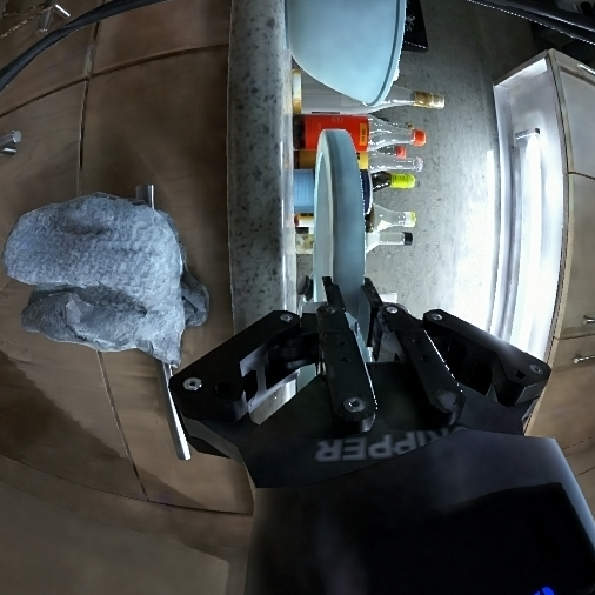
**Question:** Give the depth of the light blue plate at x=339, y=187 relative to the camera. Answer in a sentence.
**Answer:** The z-distance from the camera to the light blue plate at x=339, y=187 is 15.3 centimeters.

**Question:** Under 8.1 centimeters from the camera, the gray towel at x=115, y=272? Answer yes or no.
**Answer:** No.

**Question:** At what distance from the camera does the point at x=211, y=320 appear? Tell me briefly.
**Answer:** The camera depth at the point at x=211, y=320 is 22.0 centimeters.

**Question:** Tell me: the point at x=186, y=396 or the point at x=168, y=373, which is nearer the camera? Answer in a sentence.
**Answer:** The point at x=186, y=396 and the point at x=168, y=373 differ in depth, and the closer of them is the point at x=186, y=396.

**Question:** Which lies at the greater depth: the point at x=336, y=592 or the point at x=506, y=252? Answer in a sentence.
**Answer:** Ranking the point at x=336, y=592 and the point at x=506, y=252 by depth, the farther comes out as the point at x=506, y=252.

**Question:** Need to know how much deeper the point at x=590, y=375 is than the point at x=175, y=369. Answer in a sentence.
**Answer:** The depth of the point at x=590, y=375 exceeds that of the point at x=175, y=369 by 33.0 centimeters.

